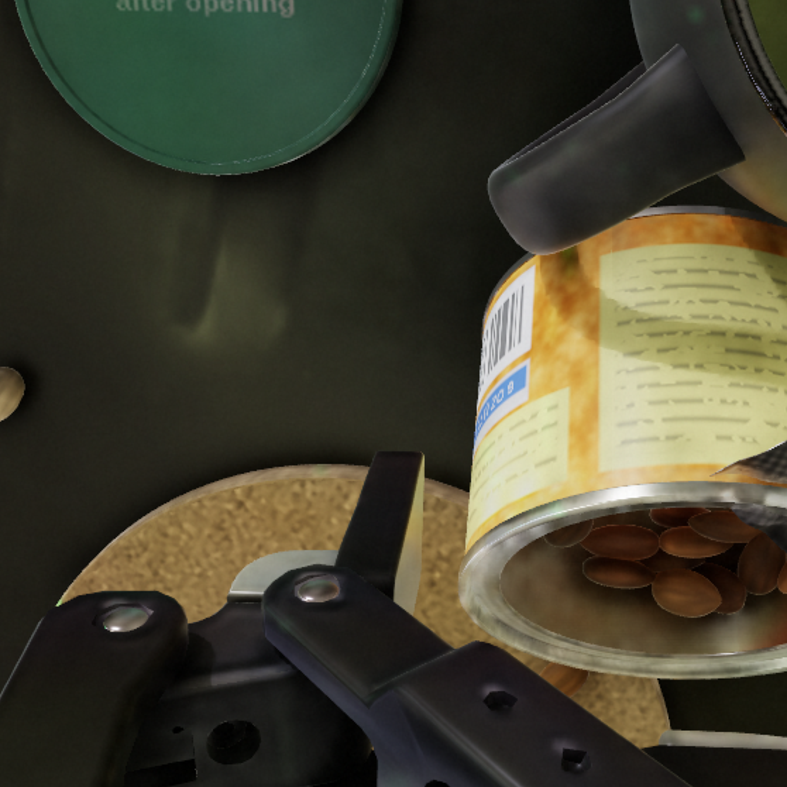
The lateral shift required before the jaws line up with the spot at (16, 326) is 15.5 cm to the left.
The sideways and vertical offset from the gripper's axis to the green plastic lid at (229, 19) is 9.2 cm to the left and 7.1 cm up.
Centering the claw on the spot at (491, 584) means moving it 3.3 cm to the left and 2.7 cm down.
